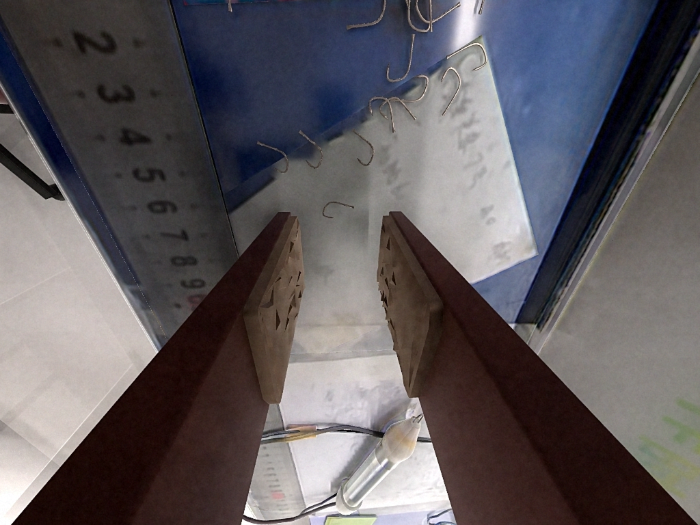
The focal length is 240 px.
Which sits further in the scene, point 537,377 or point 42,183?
point 42,183

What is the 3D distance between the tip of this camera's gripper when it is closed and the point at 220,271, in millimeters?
50

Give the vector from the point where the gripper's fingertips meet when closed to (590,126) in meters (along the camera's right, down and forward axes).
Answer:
(0.077, -0.039, 0.003)

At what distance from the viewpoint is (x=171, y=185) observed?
0.074m

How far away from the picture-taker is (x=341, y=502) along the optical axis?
0.579 feet

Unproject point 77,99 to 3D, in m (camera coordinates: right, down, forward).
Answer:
(-0.071, -0.043, 0.063)

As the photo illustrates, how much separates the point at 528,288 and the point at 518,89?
0.077 m

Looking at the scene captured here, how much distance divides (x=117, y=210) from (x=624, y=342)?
18.1 cm

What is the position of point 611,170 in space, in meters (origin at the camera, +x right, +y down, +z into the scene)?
(0.089, -0.031, 0.081)

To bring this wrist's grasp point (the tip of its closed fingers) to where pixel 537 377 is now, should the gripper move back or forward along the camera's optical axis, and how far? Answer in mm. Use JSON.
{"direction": "back", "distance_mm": 49}

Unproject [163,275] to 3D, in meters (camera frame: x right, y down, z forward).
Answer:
(-0.070, 0.005, 0.090)

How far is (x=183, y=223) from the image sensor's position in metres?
0.080

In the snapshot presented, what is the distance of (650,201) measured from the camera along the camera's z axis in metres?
0.071

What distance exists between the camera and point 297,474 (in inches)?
7.04

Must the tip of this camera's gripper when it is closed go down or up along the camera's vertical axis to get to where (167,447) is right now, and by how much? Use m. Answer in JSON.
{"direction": "down", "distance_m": 0.017}

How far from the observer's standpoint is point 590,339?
9.3cm

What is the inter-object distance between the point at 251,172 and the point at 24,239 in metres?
1.361

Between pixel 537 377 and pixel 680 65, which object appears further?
pixel 680 65

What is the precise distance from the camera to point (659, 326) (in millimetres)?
79

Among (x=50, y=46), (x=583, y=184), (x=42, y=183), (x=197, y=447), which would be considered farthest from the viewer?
(x=42, y=183)

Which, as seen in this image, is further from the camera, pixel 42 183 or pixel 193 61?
pixel 42 183

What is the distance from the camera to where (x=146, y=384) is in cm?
2.2

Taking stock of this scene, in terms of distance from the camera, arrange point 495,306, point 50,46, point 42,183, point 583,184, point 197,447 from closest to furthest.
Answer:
point 197,447
point 50,46
point 583,184
point 495,306
point 42,183

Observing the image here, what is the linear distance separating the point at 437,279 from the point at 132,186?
0.304 ft

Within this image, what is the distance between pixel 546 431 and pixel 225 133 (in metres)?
0.088

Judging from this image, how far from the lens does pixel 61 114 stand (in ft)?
0.210
